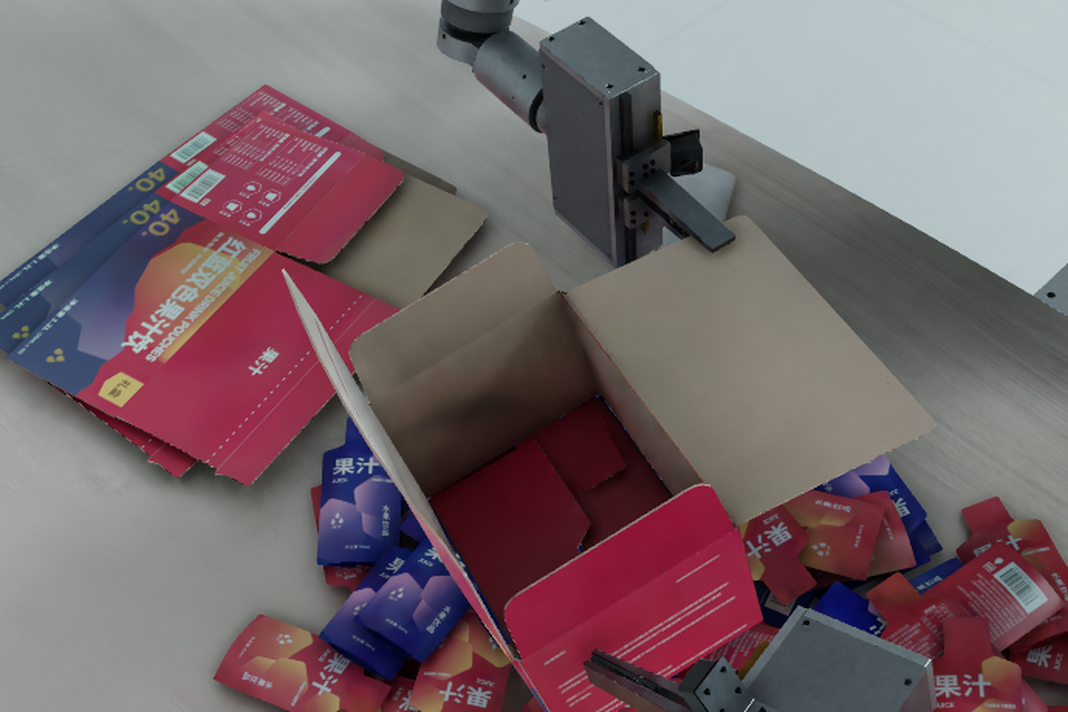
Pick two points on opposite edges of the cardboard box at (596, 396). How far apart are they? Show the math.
Real span ~ 31.0 cm
Edge pixels: (414, 513), (796, 270)
Span in pixels = sqrt((796 - 414)**2 + (513 - 270)**2) = 453 px
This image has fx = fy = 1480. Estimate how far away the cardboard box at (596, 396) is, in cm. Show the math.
Depth = focal length * real span / span in pixels = 1480 * 31.0 / 453 = 101.3 cm
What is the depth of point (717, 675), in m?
0.795
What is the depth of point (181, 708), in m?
1.118
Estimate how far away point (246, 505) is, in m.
1.228
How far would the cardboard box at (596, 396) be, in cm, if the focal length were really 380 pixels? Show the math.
Depth = focal length * real span / span in pixels = 380 * 31.0 / 453 = 26.0 cm
